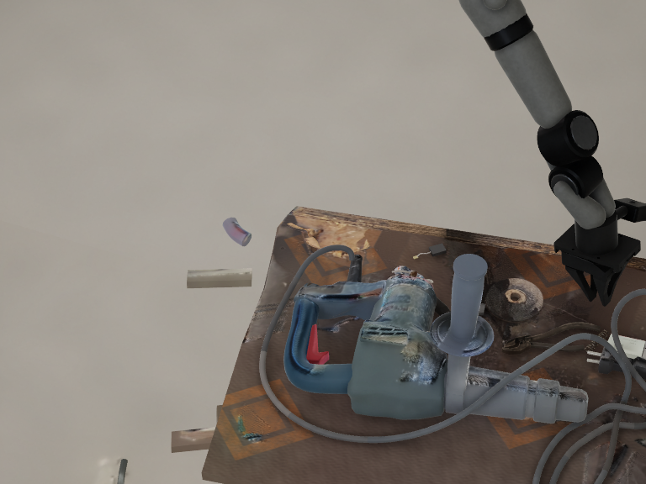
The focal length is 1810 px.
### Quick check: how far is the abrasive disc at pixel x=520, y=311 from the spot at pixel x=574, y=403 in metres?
0.22

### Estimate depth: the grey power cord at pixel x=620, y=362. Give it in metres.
2.47

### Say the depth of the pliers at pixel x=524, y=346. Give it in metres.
2.56

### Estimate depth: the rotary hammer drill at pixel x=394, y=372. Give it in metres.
2.45

